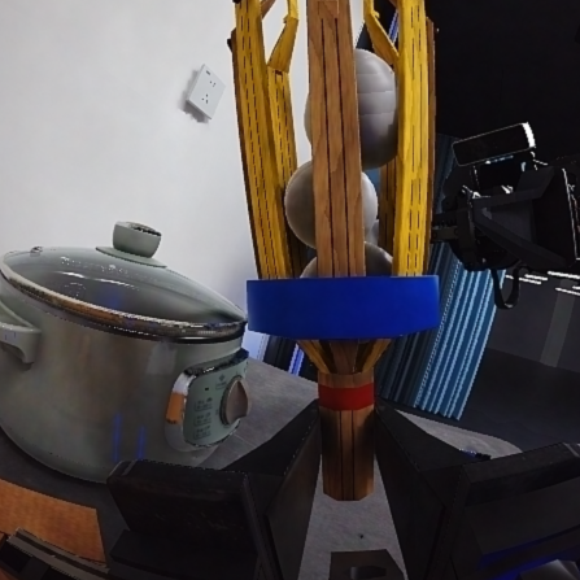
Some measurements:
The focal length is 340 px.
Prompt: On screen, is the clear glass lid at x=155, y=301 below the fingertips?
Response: No.

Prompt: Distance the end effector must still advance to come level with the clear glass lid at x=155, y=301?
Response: 81 mm.

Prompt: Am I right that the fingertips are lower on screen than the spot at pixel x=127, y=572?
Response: No.

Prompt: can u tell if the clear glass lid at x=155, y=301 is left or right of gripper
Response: Left.

